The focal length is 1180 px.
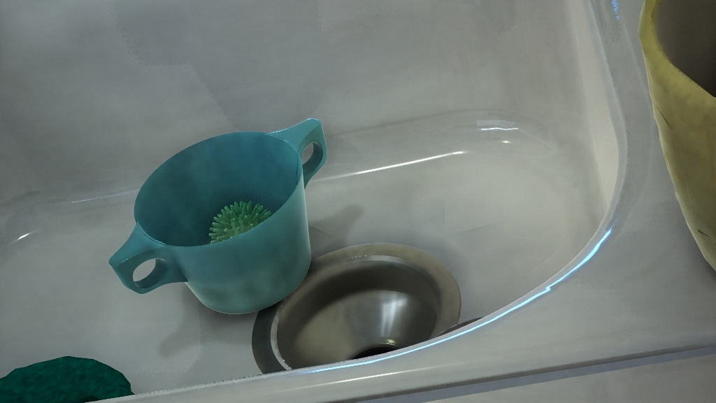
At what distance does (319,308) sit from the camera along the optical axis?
67.8cm

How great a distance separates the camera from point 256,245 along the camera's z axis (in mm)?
614

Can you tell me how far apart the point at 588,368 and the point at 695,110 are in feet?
0.253

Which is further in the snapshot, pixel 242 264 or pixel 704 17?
pixel 242 264

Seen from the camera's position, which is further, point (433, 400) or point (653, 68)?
point (433, 400)

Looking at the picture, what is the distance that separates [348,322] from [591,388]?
15.33 inches

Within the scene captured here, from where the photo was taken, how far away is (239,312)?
65.2 centimetres

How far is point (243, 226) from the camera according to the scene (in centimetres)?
65.7

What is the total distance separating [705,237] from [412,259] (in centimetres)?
36.6

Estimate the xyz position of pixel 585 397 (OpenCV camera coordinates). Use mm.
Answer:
(57, 49, 296)

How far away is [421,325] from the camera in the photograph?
26.11 inches

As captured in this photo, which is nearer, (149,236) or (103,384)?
(103,384)

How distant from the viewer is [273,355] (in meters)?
0.627

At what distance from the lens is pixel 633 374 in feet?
0.976

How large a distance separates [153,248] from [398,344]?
0.153 meters

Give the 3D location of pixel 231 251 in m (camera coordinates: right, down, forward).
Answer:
(-0.066, 0.026, 0.610)

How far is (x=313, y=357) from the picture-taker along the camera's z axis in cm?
66.7

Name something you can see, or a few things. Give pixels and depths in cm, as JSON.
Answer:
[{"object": "blue cup", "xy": [277, 261], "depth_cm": 63.2}]
